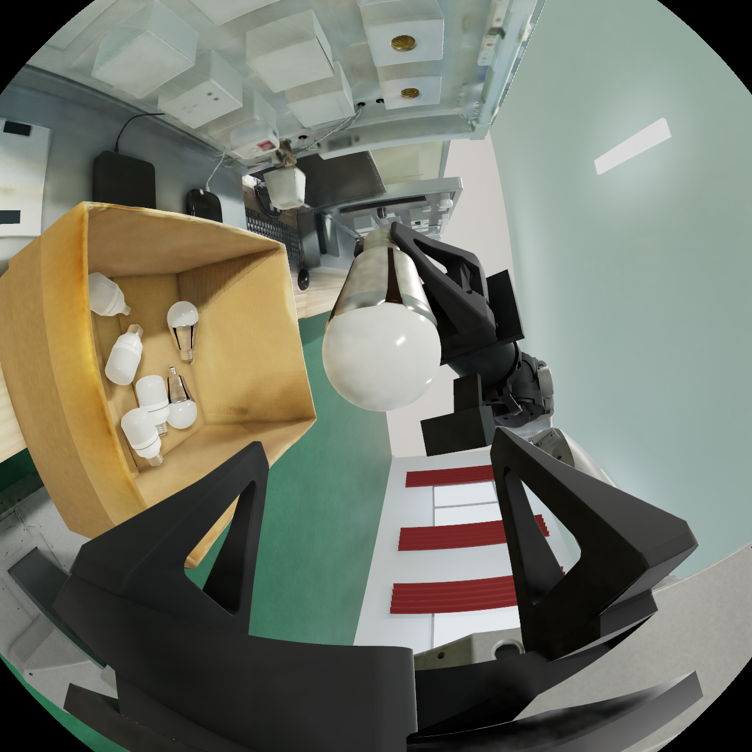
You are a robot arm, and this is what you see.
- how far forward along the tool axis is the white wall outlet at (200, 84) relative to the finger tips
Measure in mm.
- about 297 mm
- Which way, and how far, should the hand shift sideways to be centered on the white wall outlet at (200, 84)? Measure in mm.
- left: 208 mm
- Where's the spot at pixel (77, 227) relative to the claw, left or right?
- left
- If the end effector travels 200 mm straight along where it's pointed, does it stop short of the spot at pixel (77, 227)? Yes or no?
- no
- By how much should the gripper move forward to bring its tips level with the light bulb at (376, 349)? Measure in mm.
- about 35 mm
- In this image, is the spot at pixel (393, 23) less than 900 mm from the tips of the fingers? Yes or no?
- yes
